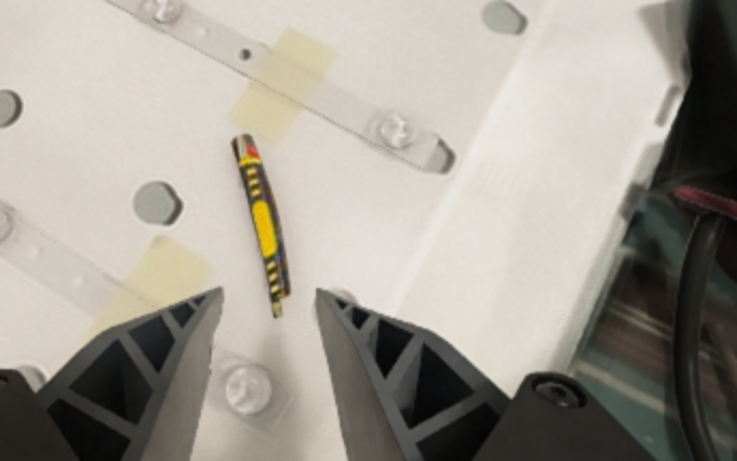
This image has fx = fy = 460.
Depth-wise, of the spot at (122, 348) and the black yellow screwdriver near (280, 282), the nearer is the spot at (122, 348).
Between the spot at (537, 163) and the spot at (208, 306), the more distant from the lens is the spot at (537, 163).
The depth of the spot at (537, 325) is 165 millimeters.
